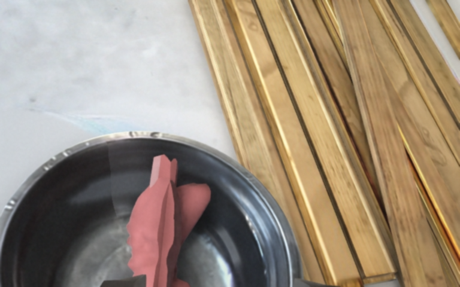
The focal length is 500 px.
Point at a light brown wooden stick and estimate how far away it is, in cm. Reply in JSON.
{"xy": [404, 229], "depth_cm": 40.0}
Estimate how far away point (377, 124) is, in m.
0.462
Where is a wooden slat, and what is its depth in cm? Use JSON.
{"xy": [290, 56], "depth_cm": 51.8}
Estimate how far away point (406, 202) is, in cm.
41.7
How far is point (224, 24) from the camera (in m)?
0.511
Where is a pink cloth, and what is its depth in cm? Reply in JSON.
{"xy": [153, 211], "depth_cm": 31.6}
